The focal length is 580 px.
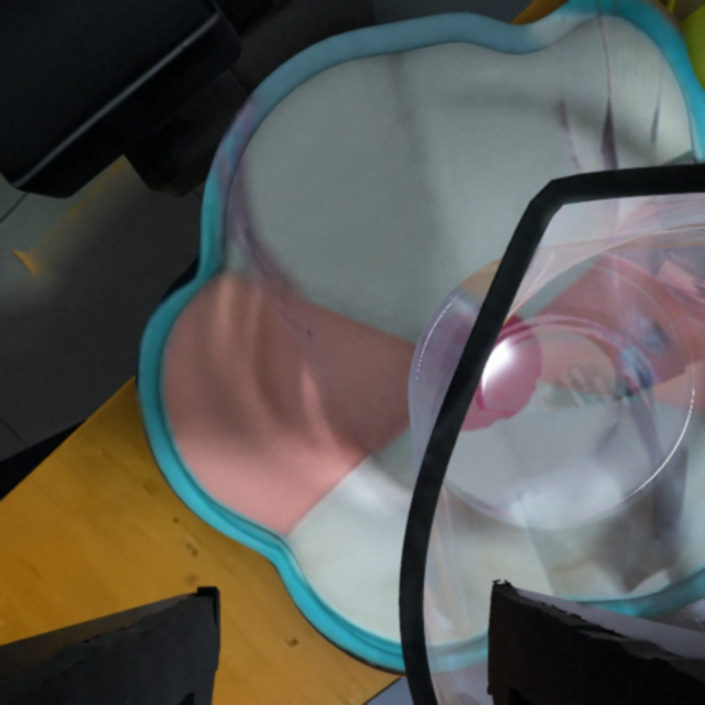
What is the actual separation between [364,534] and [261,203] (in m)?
0.112

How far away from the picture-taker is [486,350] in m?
0.066

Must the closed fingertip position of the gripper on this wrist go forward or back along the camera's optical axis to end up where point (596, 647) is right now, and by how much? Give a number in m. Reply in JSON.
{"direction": "back", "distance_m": 0.035}

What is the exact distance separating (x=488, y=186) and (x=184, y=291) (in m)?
0.098

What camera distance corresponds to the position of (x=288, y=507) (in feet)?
0.631

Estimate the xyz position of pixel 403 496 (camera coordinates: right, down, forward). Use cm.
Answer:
(1.7, 4.7, 18.8)

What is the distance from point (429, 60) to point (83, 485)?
0.601 feet

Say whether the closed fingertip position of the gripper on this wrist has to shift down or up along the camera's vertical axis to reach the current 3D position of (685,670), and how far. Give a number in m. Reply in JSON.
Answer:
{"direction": "up", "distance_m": 0.020}

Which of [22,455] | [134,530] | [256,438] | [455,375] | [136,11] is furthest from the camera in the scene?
[22,455]

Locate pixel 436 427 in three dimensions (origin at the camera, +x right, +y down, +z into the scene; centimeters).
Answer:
(1.0, 0.9, 6.8)

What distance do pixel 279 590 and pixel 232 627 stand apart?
23mm

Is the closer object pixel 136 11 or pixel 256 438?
pixel 256 438

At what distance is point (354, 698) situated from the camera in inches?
8.38

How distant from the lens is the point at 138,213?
1072 mm

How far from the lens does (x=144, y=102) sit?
33.9 centimetres

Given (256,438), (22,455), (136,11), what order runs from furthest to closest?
1. (22,455)
2. (136,11)
3. (256,438)

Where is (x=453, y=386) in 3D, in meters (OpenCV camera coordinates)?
(0.012, 0.004, 0.067)

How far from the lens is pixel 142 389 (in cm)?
18.7

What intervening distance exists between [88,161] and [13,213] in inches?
34.82

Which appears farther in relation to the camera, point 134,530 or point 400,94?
point 134,530

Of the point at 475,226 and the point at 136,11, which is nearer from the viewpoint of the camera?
the point at 475,226

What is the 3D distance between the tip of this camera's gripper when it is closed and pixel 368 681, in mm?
156

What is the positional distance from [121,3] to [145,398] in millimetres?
250

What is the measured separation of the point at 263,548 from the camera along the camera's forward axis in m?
0.192

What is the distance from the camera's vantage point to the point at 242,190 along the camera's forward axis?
0.582ft

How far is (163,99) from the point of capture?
1.146 feet

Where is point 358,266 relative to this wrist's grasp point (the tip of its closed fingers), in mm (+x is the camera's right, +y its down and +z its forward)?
(2, -65, 98)
